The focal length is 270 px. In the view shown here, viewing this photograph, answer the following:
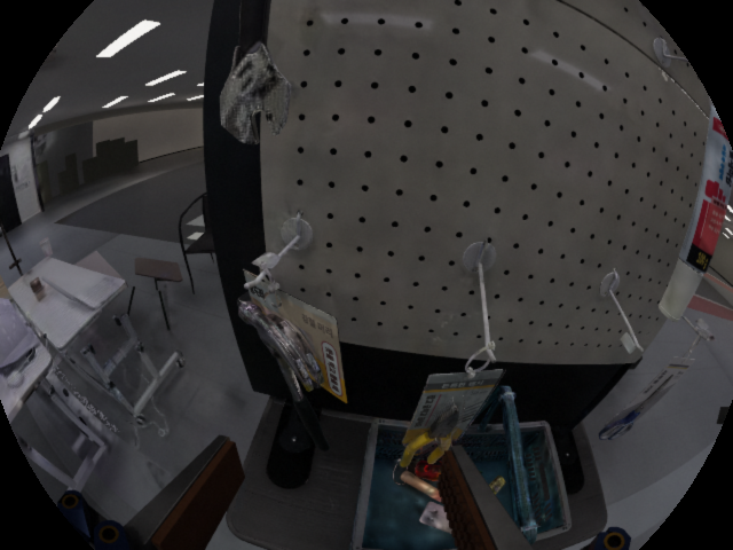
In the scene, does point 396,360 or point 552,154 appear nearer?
point 552,154

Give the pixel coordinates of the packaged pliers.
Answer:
(435, 406)

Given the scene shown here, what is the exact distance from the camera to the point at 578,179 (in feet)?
0.577

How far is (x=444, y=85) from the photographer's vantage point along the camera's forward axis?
6.37 inches

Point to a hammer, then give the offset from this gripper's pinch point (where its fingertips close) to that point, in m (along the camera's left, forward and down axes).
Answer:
[288,325], offset (0.052, 0.117, -0.030)

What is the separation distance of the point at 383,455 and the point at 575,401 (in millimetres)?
421

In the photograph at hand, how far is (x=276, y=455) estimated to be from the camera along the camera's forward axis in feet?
1.284

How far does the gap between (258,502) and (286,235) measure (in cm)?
44.1

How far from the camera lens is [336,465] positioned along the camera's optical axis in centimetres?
39.5

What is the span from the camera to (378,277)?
0.260 metres

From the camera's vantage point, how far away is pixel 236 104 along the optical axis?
0.350 feet

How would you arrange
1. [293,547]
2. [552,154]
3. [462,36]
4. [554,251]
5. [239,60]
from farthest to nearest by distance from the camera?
1. [293,547]
2. [554,251]
3. [552,154]
4. [462,36]
5. [239,60]

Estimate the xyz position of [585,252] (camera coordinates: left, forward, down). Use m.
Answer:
(-0.226, 0.209, -0.023)

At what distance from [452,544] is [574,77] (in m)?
0.623

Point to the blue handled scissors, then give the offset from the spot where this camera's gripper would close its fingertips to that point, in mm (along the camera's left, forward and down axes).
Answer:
(622, 417), offset (-426, 152, 160)

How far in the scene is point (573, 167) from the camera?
0.172 m

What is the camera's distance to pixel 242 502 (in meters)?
0.301

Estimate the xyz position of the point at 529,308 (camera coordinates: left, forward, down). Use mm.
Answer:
(-179, 253, 37)

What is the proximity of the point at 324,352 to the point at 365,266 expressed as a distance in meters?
0.096

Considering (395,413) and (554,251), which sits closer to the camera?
(554,251)
